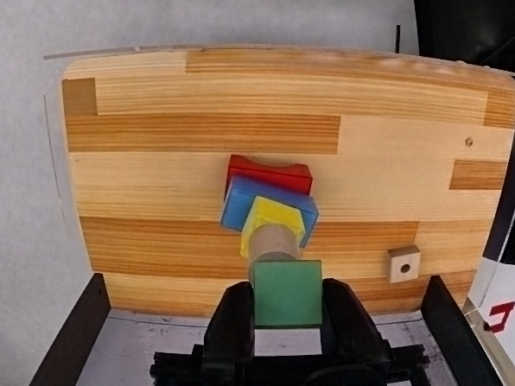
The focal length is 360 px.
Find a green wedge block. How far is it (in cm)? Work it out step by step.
Pixel: (276, 281)
Opposite edges: (288, 260), (288, 329)
Span in pixels = 329 - 260 = 69 px
Physical span ≈ 2.9 cm
Distance = focal length * physical span / span in pixels = 360 * 2.9 / 69 = 15.1 cm
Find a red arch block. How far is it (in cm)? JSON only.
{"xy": [303, 180], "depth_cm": 25.2}
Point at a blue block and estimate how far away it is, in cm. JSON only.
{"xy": [233, 201], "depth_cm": 22.7}
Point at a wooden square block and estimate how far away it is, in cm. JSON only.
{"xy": [398, 262], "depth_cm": 29.8}
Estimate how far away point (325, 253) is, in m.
0.309
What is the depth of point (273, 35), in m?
0.739
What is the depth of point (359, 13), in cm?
71.7
